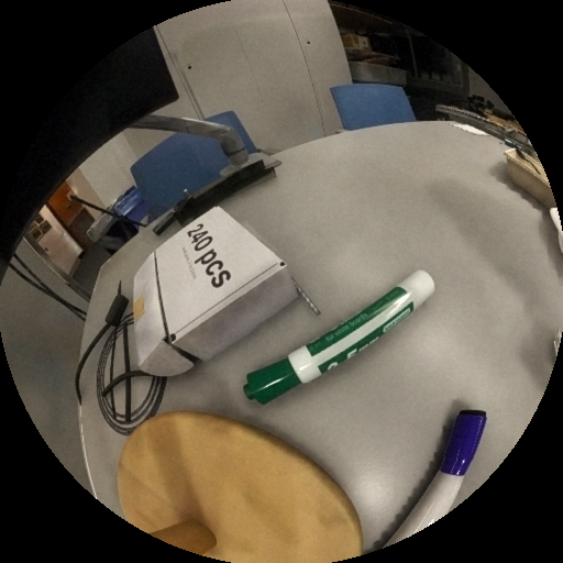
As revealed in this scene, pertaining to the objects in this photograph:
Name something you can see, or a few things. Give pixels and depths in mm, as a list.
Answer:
- green marker (372, 320): 88 mm
- black angular bar (183, 211): 217 mm
- white small box (228, 284): 105 mm

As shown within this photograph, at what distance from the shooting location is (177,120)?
0.732 ft

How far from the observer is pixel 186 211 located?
22.4 centimetres

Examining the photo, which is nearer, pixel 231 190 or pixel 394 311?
pixel 394 311

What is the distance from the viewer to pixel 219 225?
0.147m

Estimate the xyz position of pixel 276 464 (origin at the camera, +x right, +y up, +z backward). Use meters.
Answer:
(-0.002, -0.081, -0.061)

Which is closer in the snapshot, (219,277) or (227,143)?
(219,277)

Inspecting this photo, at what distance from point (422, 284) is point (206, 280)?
12.5 cm

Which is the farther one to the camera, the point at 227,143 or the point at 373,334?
the point at 227,143

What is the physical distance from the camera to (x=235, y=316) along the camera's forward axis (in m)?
0.105

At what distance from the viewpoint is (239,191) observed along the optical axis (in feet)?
0.829

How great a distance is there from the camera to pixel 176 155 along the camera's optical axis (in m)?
0.569

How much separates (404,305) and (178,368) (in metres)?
0.138

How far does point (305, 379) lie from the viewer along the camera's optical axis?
8.5 centimetres

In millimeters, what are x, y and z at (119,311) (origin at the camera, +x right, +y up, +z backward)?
(-181, -34, -166)

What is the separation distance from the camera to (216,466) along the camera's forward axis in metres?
0.063

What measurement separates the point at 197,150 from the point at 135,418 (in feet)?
2.670

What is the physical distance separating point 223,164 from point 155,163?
27.3cm
